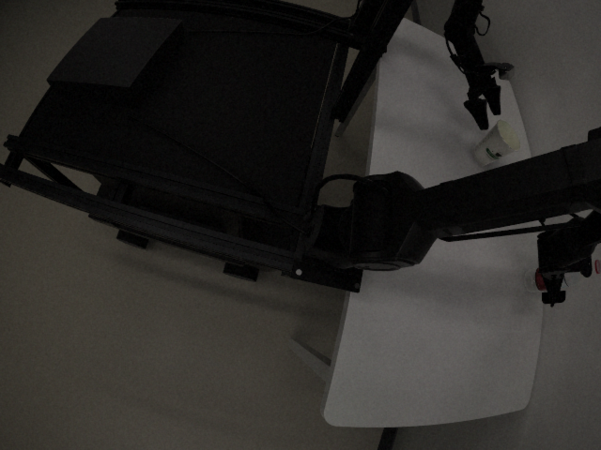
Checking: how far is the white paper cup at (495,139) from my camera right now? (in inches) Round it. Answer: 20 inches
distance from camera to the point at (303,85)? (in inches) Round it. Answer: 22 inches
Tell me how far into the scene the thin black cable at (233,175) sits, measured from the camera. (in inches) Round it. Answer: 18 inches
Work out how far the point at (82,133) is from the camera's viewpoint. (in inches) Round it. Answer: 17 inches
